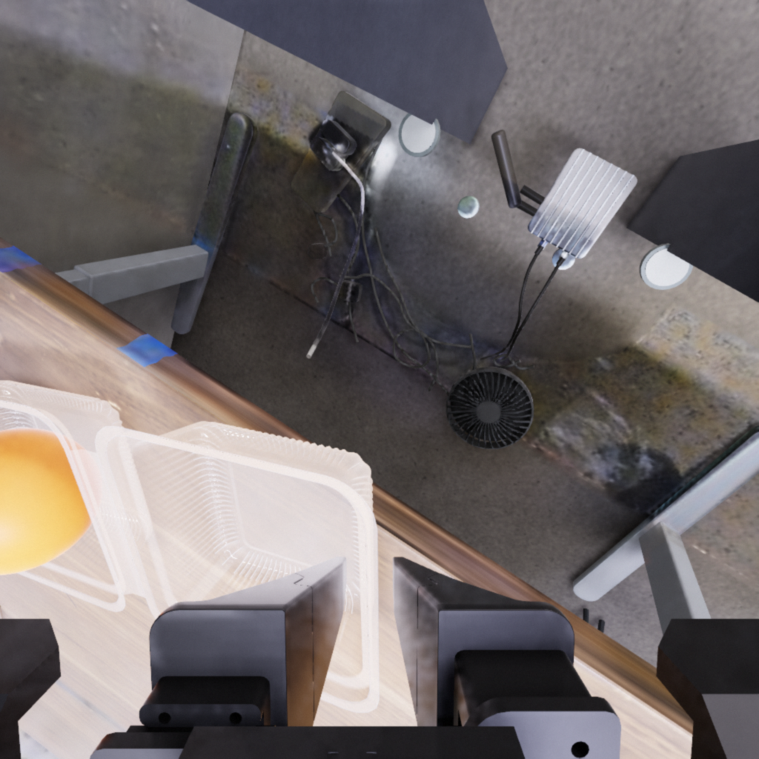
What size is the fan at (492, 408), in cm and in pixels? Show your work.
Physical span ≈ 20.7 cm
Edge pixels: (446, 408), (533, 408)
Span in pixels = 533 − 446 = 87 px
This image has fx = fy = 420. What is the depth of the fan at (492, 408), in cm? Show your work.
Distance from the camera = focal length × physical span ÷ span in pixels = 420 × 20.7 ÷ 87 = 99.9 cm
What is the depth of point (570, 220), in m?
0.557
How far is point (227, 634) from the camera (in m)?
0.090
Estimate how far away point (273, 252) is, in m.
1.146
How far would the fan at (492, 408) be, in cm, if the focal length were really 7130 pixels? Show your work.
Distance from the camera = focal length × physical span ÷ span in pixels = 7130 × 20.7 ÷ 87 = 1696.4 cm
